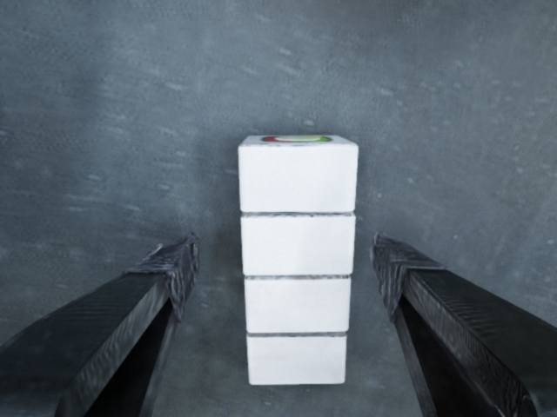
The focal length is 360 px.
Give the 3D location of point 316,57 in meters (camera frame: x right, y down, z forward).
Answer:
(0.014, -0.057, 0.135)

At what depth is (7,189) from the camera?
15.1 cm

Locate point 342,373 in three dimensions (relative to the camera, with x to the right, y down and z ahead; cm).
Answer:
(2.4, 6.1, 13.2)

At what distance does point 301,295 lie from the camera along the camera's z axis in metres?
0.122

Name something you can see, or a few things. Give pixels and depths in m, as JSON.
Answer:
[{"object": "white sushi slice", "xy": [285, 240], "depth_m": 0.116}]

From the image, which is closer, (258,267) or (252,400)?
(258,267)

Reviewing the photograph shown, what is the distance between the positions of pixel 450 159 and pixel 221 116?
9.4cm

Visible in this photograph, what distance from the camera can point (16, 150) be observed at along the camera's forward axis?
0.478 ft

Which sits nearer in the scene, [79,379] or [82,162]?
[79,379]

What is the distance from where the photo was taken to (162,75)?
0.450ft

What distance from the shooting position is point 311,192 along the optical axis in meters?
0.111

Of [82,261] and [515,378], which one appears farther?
[82,261]

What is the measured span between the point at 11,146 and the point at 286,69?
0.115 meters

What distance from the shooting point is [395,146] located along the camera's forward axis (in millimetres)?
144

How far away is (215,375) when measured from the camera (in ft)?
0.583

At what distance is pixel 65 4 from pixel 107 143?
2.00 inches

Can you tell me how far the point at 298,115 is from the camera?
141 millimetres
